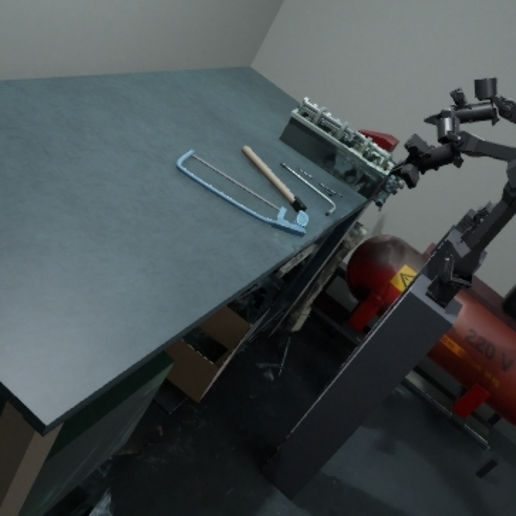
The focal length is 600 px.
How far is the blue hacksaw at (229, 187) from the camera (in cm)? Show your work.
Actual span: about 36.1 cm
Edges: (178, 159), (305, 229)
Span in the image = sqrt((305 - 178)^2 + (229 - 159)^2) = 145 px
Depth = focal length * actual span / span in the image = 600 * 36.1 / 145 = 149.4 cm
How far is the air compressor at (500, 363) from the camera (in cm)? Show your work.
Actual span: about 51.8 cm
Edges: (496, 413), (508, 292)
Span in the image = sqrt((508 - 496)^2 + (413 - 292)^2) = 122 px
Depth = focal length * actual span / span in the image = 600 * 51.8 / 122 = 254.8 cm
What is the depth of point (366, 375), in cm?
170.1
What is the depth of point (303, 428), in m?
1.859
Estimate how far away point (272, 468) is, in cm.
196.7
